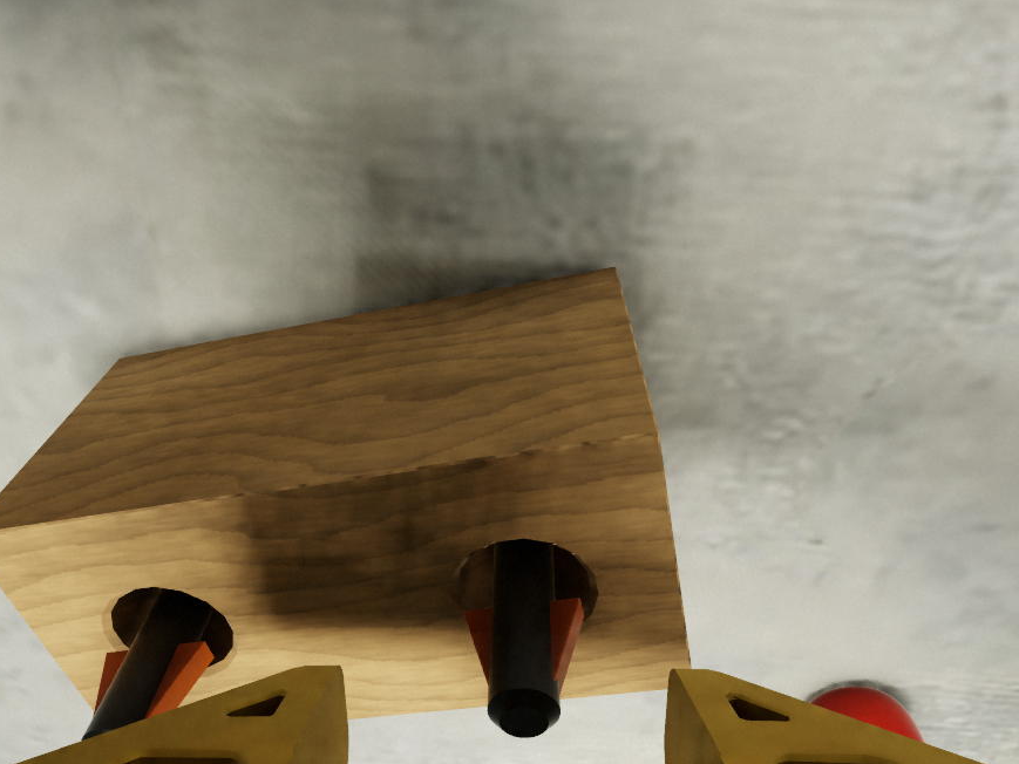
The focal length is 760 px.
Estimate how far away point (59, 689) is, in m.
0.21
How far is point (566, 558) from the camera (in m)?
0.12
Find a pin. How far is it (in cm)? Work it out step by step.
Pixel: (527, 623)
Edges: (475, 649), (582, 623)
Span in the image = √((582 − 475)² + (649 − 623)²) = 110 px
True span ≈ 1.5 cm
Distance = focal length × true span / span in the image = 760 × 1.5 / 110 = 10.4 cm
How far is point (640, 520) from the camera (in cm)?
10.1
